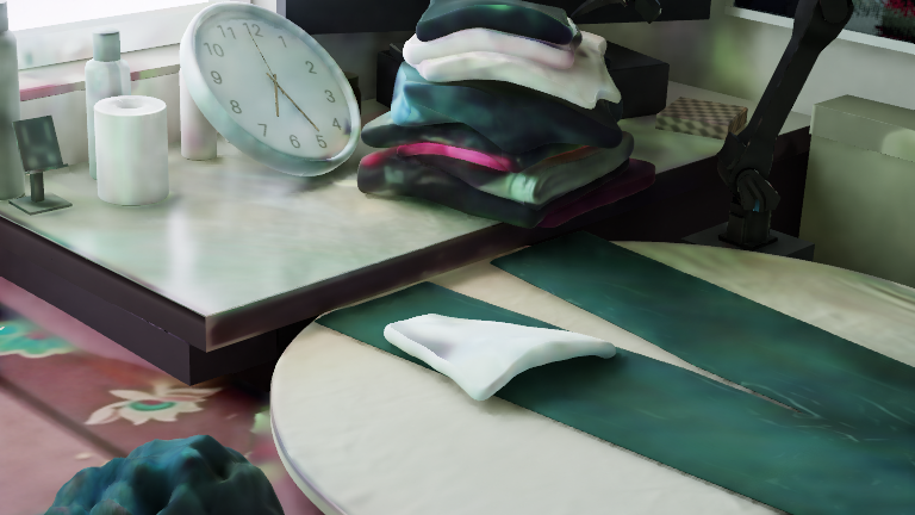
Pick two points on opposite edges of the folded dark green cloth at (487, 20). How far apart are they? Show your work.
Actual span ≈ 20.3 cm
Edge pixels: (420, 19), (569, 23)
Apparent span = √((569 - 420)² + (23 - 19)²) = 149 px
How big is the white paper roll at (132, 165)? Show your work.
Actual span ≈ 16.1 cm
Edge pixels: (129, 95), (134, 206)
Apparent span = √((134 - 129)² + (206 - 95)²) = 111 px
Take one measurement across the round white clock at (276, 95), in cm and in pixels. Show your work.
Actual span ≈ 30.6 cm
Edge pixels: (196, 15), (342, 161)
Apparent span = √((342 - 196)² + (161 - 15)²) = 206 px
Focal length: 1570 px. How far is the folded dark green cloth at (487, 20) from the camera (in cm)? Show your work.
Depth = focal length · actual span / apparent span = 1570 · 20.3 / 149 = 213.9 cm
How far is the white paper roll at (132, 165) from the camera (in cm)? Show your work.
Depth = focal length · actual span / apparent span = 1570 · 16.1 / 111 = 227.7 cm
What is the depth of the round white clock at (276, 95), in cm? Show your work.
Depth = focal length · actual span / apparent span = 1570 · 30.6 / 206 = 233.2 cm
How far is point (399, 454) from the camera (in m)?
1.65
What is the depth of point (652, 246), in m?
2.26
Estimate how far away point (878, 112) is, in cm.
260.7
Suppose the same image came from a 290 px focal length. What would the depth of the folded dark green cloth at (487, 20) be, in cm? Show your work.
Depth = focal length · actual span / apparent span = 290 · 20.3 / 149 = 39.5 cm
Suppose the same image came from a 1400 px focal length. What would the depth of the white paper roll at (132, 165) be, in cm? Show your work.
Depth = focal length · actual span / apparent span = 1400 · 16.1 / 111 = 203.1 cm
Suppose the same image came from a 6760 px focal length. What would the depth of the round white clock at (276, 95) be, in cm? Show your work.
Depth = focal length · actual span / apparent span = 6760 · 30.6 / 206 = 1004.2 cm
